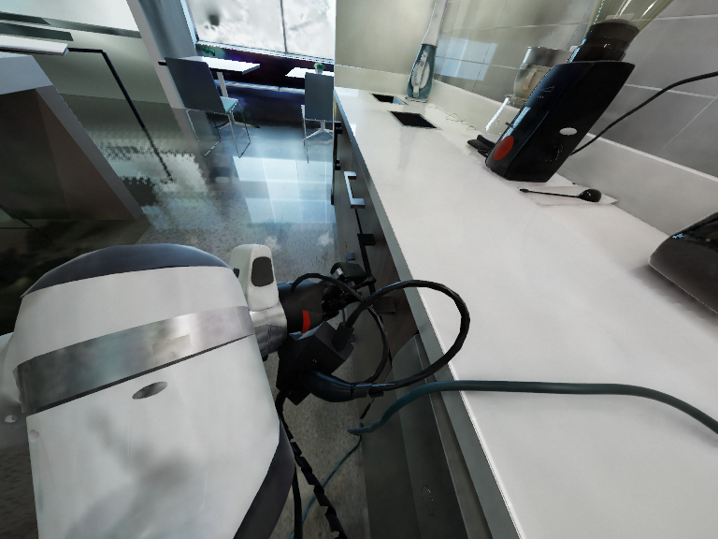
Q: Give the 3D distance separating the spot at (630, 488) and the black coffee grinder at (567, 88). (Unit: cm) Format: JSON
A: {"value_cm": 62.5}
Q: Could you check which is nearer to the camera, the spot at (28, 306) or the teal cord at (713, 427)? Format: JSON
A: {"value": "spot at (28, 306)"}
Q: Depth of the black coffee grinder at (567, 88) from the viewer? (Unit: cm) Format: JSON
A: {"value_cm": 42.4}
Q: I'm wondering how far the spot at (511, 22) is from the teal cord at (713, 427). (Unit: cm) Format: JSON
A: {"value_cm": 124.4}
